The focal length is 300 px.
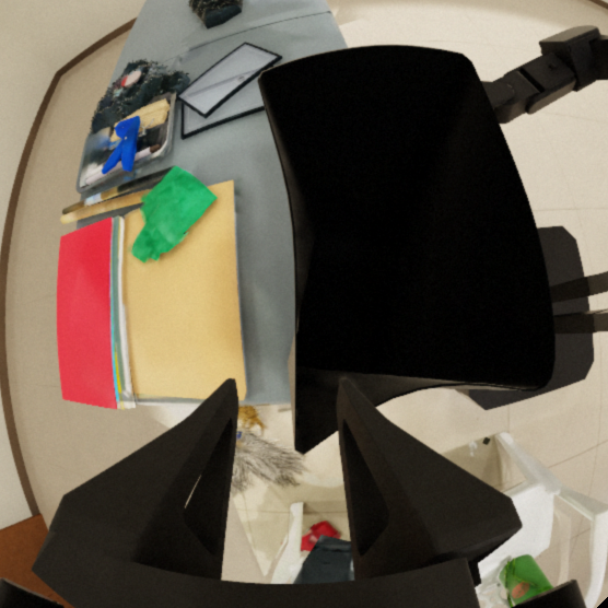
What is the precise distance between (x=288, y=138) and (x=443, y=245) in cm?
16.4

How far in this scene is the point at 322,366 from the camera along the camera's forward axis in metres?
0.464

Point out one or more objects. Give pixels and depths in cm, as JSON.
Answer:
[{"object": "red rectangular sheet", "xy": [93, 332], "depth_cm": 50.9}, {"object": "black fringed decoration", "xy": [108, 108], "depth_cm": 54.9}, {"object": "tan rectangular board", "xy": [172, 327], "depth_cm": 49.4}]

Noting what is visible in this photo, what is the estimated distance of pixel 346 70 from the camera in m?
0.163

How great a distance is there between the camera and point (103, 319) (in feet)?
1.661

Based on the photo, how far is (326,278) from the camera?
1.561 ft

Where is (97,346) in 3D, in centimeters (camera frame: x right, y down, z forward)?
(-41.8, 8.9, 50.4)

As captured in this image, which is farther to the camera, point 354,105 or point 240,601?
point 354,105

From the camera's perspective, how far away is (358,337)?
459mm

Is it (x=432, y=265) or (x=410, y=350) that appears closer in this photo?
(x=432, y=265)

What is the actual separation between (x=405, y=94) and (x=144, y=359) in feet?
1.849

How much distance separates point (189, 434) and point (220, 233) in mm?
466

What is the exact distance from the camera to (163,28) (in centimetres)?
65.3

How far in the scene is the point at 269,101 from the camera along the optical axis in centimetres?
17.5

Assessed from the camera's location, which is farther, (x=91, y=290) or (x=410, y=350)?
(x=91, y=290)

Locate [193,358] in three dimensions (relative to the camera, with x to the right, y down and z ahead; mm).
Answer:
(-188, 93, 480)

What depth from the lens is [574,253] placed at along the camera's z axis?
0.821m

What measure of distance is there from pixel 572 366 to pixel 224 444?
4.158 feet
